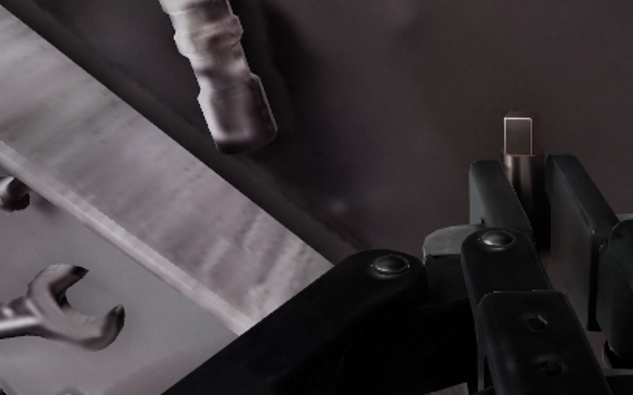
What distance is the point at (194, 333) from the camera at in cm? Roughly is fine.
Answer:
26 centimetres
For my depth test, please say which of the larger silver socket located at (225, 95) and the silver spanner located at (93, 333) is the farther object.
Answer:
the silver spanner
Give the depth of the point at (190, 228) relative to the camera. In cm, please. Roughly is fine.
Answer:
20 centimetres
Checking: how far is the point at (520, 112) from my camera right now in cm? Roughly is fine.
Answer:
16 centimetres
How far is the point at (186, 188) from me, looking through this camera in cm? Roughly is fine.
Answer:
21 centimetres
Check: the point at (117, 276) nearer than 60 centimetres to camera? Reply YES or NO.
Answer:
YES
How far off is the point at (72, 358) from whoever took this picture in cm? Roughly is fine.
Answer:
28 centimetres
